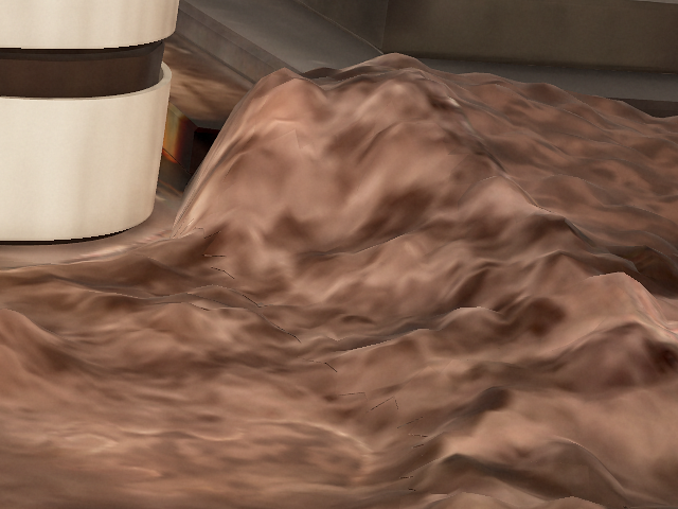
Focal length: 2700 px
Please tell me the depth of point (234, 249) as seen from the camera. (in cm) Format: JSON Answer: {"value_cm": 54.7}
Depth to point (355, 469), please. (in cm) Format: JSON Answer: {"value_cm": 45.1}
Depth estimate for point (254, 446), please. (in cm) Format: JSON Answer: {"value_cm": 45.5}
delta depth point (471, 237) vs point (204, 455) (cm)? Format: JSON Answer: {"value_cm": 8.3}
